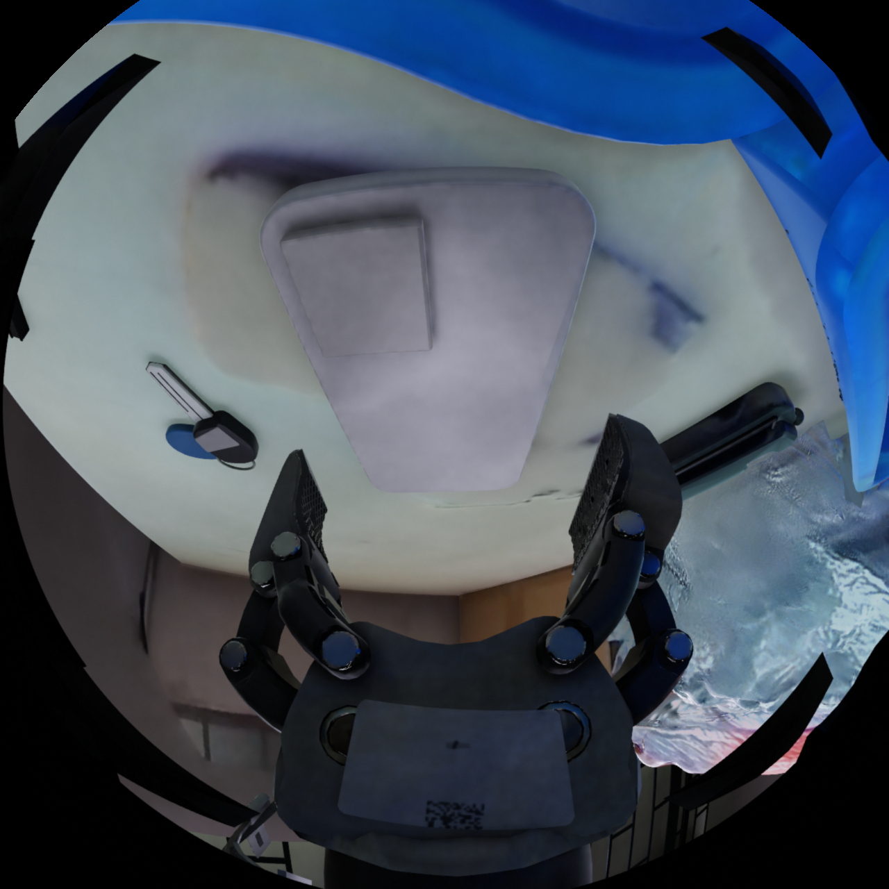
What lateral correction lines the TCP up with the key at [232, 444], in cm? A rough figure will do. left: 10 cm
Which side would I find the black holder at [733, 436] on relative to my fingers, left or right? right
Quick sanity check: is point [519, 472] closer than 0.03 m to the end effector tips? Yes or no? no
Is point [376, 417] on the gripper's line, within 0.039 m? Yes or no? yes
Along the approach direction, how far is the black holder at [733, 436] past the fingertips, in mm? 8 mm
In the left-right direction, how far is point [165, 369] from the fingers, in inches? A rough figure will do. left: 4 in
